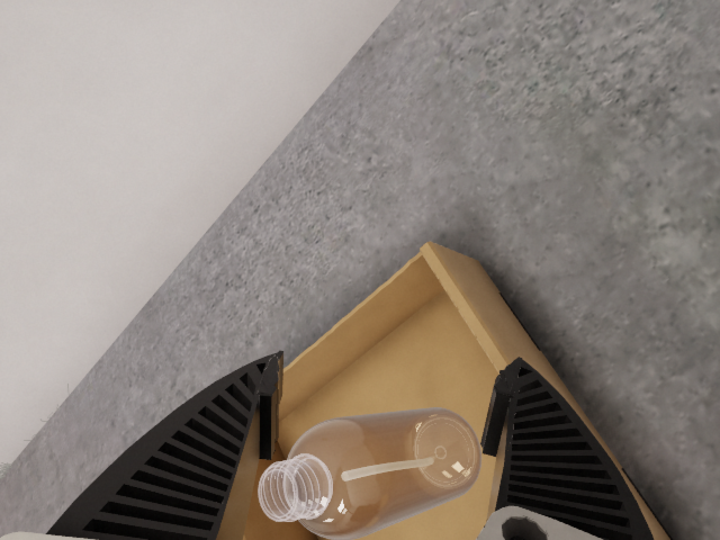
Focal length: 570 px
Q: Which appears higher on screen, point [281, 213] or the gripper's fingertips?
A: point [281, 213]
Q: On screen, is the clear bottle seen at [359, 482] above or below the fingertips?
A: below
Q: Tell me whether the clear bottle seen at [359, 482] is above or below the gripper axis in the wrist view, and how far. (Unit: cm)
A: 6.2 cm down
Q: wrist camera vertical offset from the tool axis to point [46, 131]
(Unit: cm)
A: 1.4 cm up
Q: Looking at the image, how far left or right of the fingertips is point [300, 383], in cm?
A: 3.0 cm left
